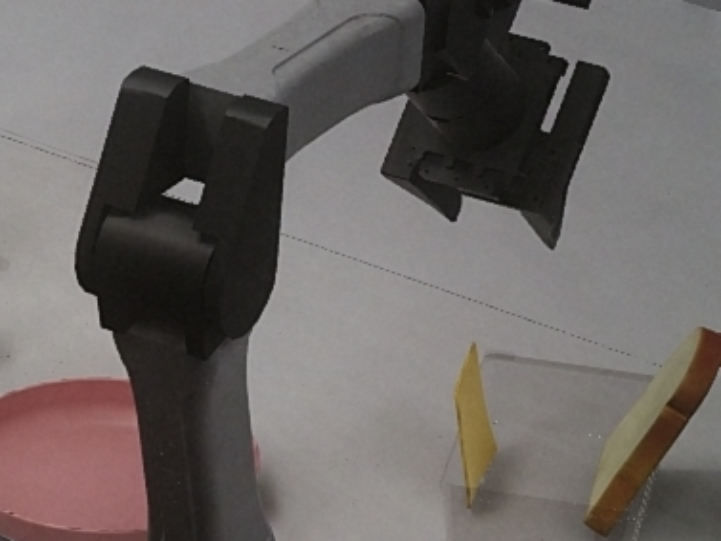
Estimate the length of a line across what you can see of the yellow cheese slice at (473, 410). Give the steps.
Actual span ≈ 8.4 cm
Edges: (467, 355), (482, 475)
Span in the image = √((482 - 467)² + (475 - 355)²) = 121 px
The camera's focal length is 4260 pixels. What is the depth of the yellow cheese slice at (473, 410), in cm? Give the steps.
Distance from the camera = focal length · actual span / span in the image = 4260 · 8.4 / 121 = 295.7 cm
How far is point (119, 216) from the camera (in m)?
2.258
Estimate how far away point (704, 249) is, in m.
3.186
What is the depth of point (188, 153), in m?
2.281
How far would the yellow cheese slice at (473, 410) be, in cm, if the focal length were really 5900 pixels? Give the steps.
Distance from the camera = focal length · actual span / span in the image = 5900 · 8.4 / 121 = 409.6 cm
